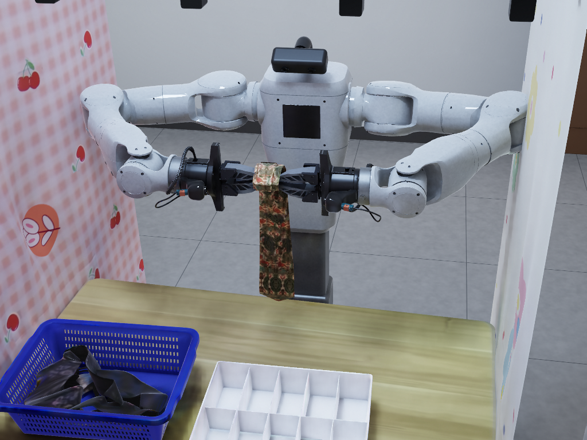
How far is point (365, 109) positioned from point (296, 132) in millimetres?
171

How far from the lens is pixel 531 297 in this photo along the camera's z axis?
3.614 feet

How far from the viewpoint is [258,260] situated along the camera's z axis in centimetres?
335.7

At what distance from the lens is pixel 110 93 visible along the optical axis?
1769mm

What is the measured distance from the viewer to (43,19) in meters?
1.656

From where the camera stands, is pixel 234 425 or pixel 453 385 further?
pixel 453 385

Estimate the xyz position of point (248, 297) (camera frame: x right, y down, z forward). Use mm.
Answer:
(-111, 190, 1878)

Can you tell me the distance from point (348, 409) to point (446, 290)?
5.516 ft

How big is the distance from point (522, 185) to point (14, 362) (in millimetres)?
1075

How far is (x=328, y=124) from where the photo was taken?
69.77 inches

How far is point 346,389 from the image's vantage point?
1.549 metres

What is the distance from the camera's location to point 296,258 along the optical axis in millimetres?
2020

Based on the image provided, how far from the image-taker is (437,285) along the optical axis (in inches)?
124.66

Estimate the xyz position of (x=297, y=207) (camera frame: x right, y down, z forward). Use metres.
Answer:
(0.009, -0.032, 1.914)

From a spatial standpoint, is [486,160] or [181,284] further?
[181,284]

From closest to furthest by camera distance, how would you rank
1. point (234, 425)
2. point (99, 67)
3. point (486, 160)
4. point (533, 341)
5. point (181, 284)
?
1. point (234, 425)
2. point (486, 160)
3. point (99, 67)
4. point (533, 341)
5. point (181, 284)

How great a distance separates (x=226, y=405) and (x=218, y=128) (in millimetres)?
665
